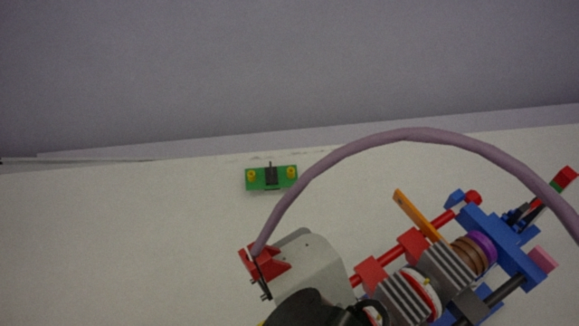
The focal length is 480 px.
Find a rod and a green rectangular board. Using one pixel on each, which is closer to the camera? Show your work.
Rod: at (502, 291), depth ≈ 51.4 cm
Green rectangular board: at (277, 178), depth ≈ 75.3 cm
Compare the depths: 51.4 < 75.3
Answer: rod
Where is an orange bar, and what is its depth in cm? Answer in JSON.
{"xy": [429, 232], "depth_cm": 53.8}
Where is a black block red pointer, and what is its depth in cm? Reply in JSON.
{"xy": [525, 211], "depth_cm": 52.1}
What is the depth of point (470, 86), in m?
0.839
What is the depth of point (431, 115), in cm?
89.8
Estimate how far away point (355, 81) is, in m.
0.798
